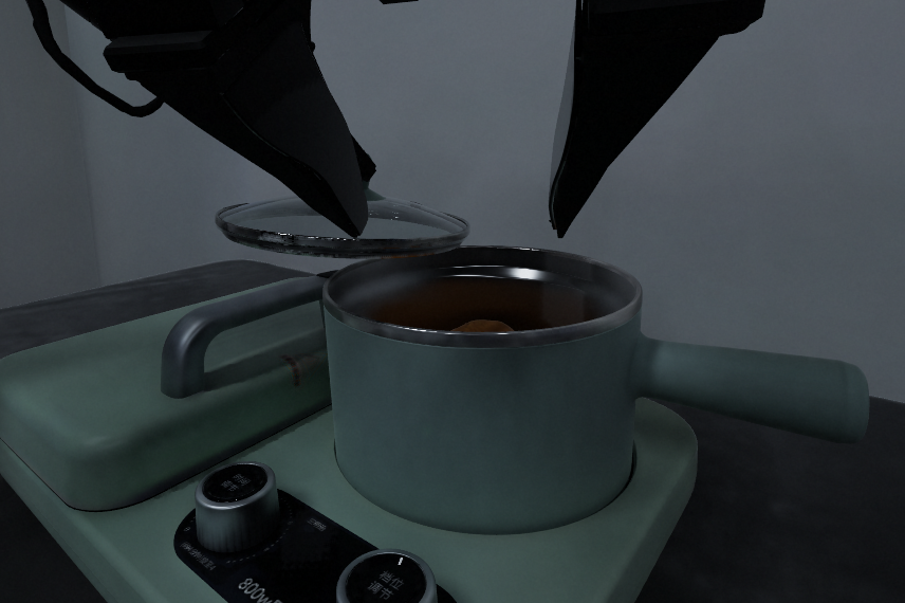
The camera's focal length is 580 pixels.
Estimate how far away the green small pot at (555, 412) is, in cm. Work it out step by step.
Actual size ~ 20.9 cm
Opposite edges: (332, 403), (836, 359)
Size in pixels = sqrt((836 - 332)**2 + (403 - 359)**2) = 506 px
Depth = focal length * actual size / size in pixels = 580 * 20.9 / 506 = 24.0 cm
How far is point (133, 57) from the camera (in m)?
0.124
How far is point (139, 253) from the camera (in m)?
1.298
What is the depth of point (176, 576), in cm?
21.7
